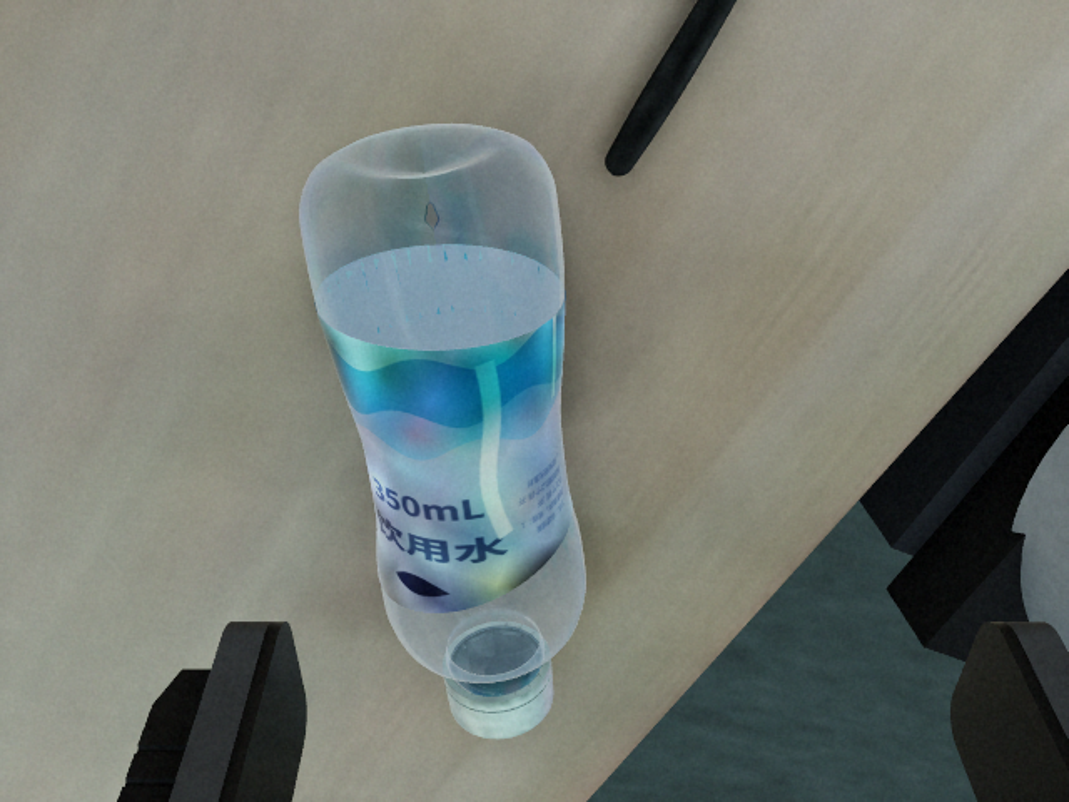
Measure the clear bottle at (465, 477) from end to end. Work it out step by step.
True size ≈ 14.4 cm
Opposite edges: (416, 125), (497, 696)
Apparent size = √((497 - 416)² + (696 - 125)²) = 577 px
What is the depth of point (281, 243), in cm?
24.7
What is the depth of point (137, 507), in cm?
28.1
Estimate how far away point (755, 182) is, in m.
0.255
